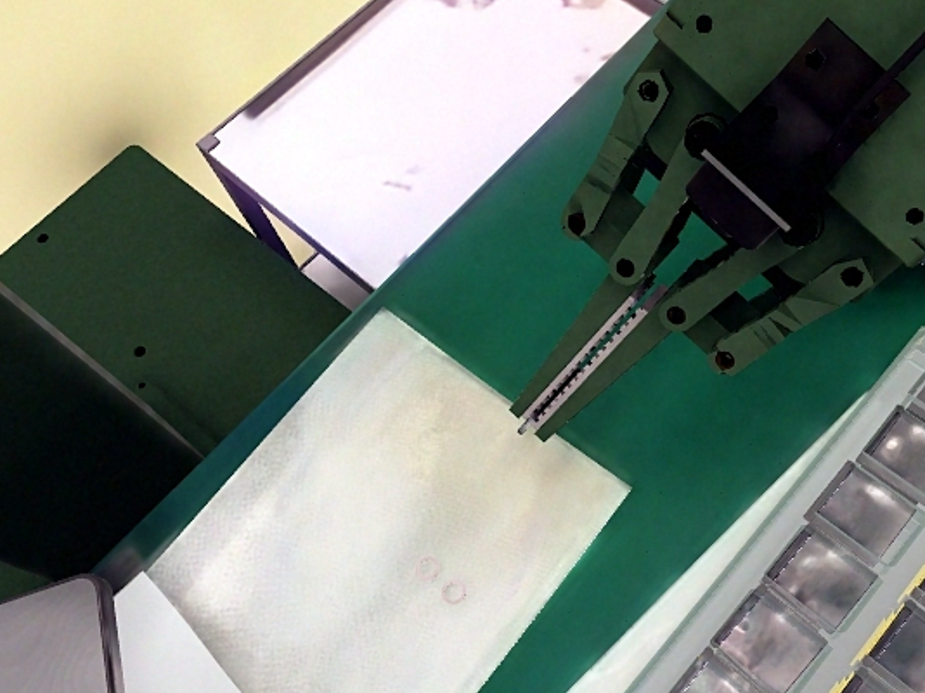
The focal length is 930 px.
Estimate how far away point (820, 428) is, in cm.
37.1
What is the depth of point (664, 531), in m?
0.360
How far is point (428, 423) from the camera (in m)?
0.385
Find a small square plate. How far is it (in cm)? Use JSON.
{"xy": [764, 657], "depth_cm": 30.2}
